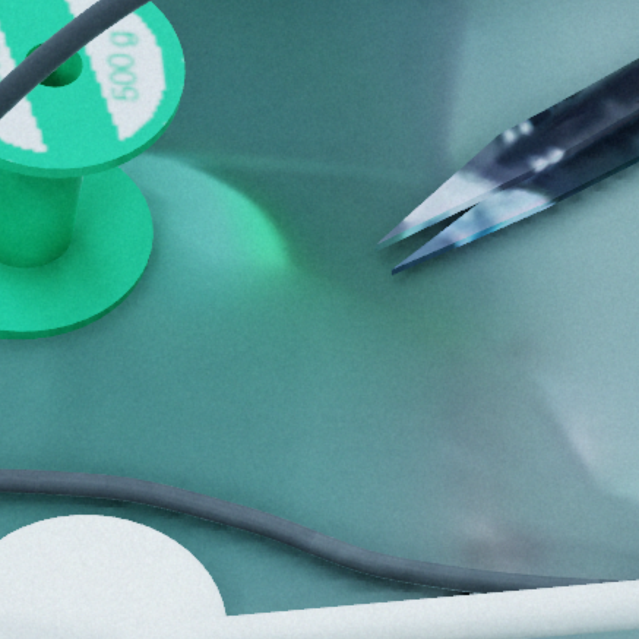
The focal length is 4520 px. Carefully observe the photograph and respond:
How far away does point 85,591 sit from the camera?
99.1 centimetres

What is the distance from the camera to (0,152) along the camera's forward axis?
100.7 centimetres

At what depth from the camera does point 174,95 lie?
1025 mm

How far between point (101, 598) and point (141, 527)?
0.074ft

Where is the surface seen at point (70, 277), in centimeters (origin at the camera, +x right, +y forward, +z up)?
(-5.8, 105.7, 1.0)

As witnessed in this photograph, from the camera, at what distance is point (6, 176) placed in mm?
1038

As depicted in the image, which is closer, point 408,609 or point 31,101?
point 408,609

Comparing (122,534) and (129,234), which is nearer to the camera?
(122,534)

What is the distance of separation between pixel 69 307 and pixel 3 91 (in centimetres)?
20.4

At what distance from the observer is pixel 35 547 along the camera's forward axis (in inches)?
39.29

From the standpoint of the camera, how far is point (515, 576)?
1.008 metres

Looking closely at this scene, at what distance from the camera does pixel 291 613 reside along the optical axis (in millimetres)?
966

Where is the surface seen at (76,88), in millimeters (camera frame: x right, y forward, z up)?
(-55, 1022, 52)

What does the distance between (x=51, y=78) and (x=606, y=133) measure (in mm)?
145

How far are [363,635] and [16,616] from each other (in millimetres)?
81

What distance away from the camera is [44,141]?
39.81 inches

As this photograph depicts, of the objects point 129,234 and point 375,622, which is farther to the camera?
point 129,234
